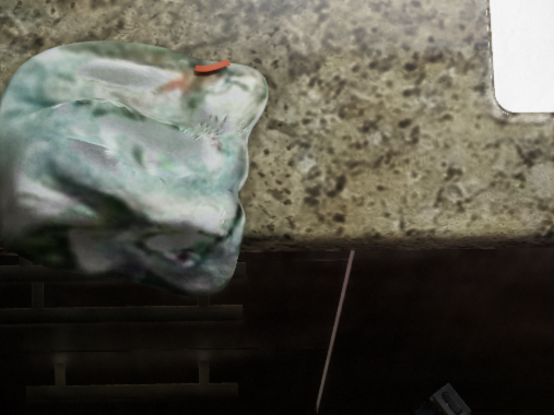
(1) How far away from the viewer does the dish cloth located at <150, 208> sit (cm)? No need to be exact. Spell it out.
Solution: One hundred fifty-seven centimetres.
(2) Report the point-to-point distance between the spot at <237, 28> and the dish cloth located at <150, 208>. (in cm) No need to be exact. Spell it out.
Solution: Sixteen centimetres.
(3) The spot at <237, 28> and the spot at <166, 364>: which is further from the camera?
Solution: The spot at <166, 364>.
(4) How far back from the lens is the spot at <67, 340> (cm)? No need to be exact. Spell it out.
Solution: Two hundred centimetres.
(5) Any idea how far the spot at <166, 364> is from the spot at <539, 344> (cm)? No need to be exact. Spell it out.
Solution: Thirty-three centimetres.
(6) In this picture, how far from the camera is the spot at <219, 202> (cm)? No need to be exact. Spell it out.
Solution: One hundred fifty-eight centimetres.
